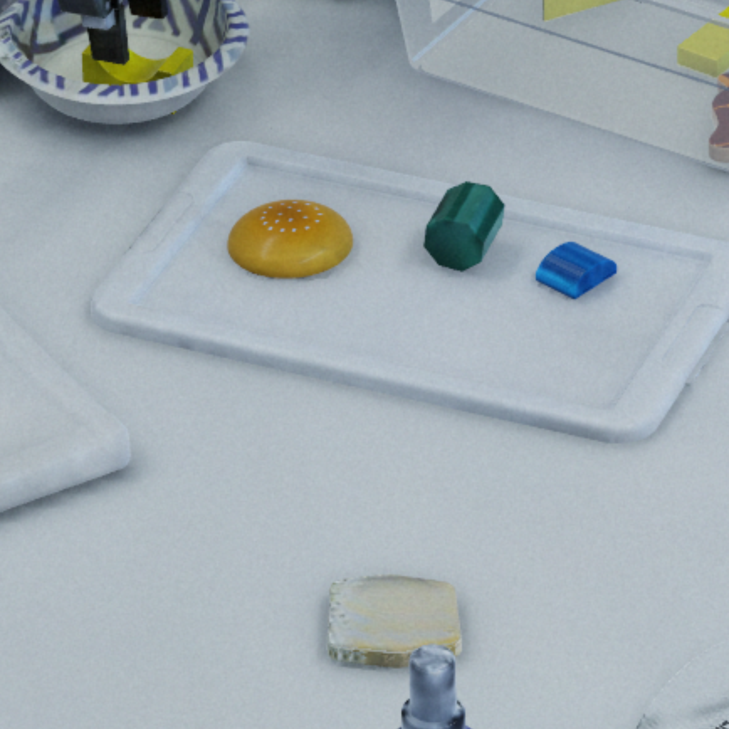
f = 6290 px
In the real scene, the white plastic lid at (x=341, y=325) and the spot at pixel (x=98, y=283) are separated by 15 centimeters, point to point.
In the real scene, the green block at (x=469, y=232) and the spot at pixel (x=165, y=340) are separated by 18 centimeters, point to point.
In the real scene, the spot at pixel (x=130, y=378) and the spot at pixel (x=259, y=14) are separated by 39 centimeters, point to point.
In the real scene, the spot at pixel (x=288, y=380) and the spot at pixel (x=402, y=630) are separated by 25 centimeters, point to point.
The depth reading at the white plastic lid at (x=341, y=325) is 352 centimeters.
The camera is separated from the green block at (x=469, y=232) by 354 centimeters.
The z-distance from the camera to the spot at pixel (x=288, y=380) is 349 centimeters.
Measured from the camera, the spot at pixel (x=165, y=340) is 352 centimeters away.
